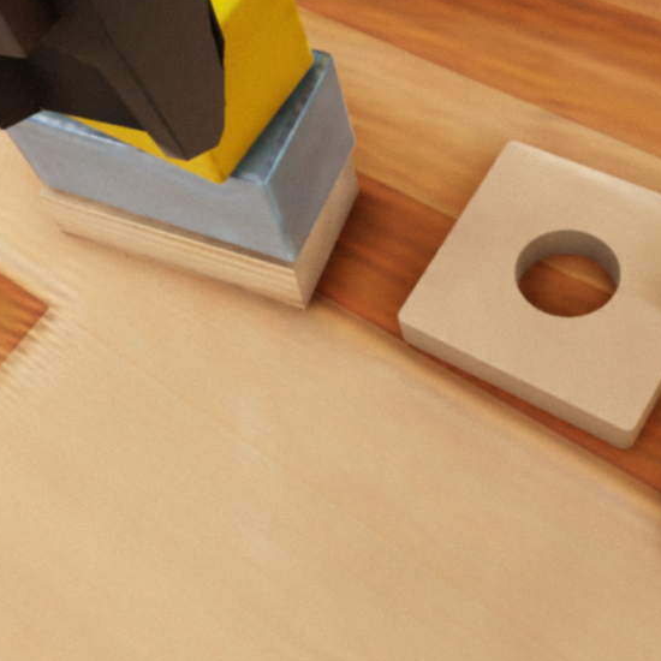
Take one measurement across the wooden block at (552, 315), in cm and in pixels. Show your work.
True size: about 4.5 cm
Edge pixels: (513, 394), (620, 179)
Apparent size = sqrt((620 - 513)^2 + (394 - 179)^2) = 240 px
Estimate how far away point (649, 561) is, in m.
0.177
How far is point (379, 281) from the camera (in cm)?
21.6
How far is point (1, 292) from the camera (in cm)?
24.1
